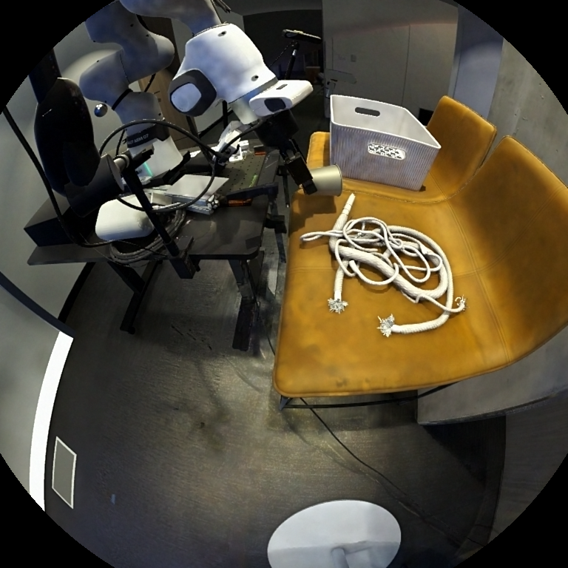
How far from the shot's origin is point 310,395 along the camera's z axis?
0.270m

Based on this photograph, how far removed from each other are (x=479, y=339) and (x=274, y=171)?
24.66 inches

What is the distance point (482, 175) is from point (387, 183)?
0.881 ft

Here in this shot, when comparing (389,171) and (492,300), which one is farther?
(389,171)

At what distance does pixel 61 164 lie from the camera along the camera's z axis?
0.061 m

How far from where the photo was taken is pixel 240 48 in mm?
184

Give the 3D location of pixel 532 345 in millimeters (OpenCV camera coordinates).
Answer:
(398, 99, 195)

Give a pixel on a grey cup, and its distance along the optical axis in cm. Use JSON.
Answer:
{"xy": [325, 184], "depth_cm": 40.6}

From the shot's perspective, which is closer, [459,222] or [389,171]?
[459,222]

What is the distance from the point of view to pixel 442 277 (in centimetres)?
37.2

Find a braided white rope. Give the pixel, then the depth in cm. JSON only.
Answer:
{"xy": [433, 245], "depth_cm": 41.7}

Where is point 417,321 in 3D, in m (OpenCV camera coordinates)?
(0.223, 0.062, 0.333)

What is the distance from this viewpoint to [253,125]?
30.8 centimetres

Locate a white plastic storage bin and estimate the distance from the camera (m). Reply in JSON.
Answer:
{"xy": [404, 173], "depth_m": 0.499}

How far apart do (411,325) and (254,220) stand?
0.362 meters

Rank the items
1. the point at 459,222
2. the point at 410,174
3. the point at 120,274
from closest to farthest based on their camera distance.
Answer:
1. the point at 459,222
2. the point at 410,174
3. the point at 120,274

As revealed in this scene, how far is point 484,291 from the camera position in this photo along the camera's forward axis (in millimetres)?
332

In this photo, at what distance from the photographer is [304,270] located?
0.414 metres

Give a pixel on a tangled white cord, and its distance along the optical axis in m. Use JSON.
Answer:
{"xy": [384, 225], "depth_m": 0.436}

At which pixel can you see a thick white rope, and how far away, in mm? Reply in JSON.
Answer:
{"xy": [444, 277], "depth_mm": 369}

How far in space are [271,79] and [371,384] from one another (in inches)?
17.89

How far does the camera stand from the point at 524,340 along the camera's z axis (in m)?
0.212
